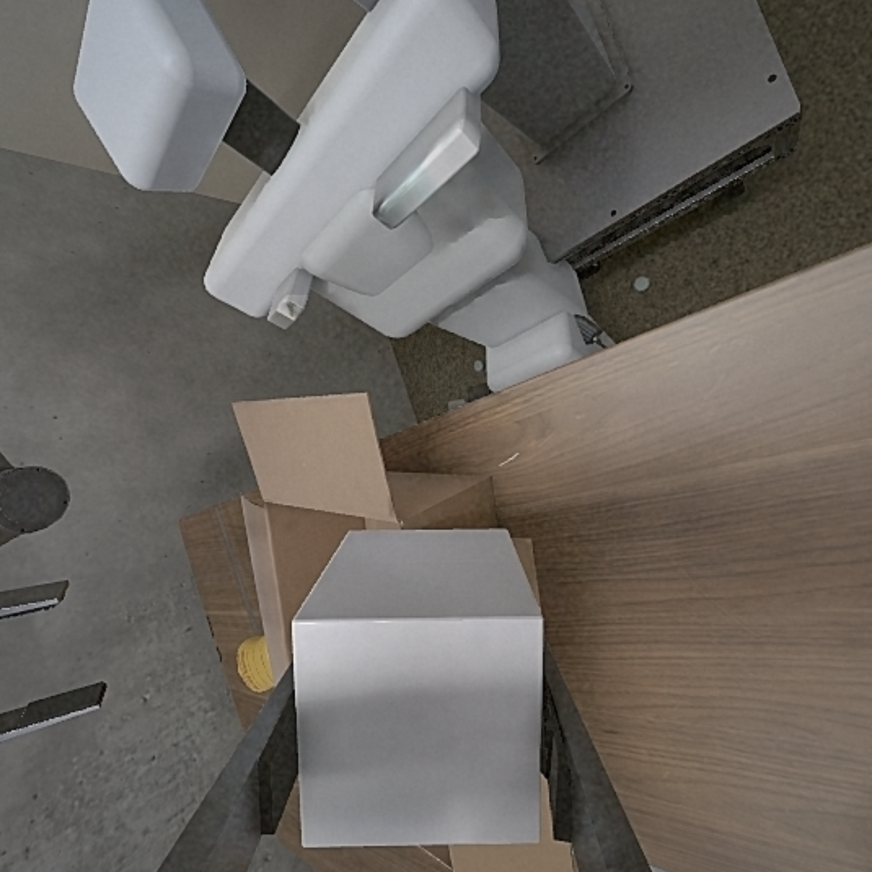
[request] is the white cube seen at x=401, y=703 over 4 centimeters wide
A. No
B. Yes
[reply] B.
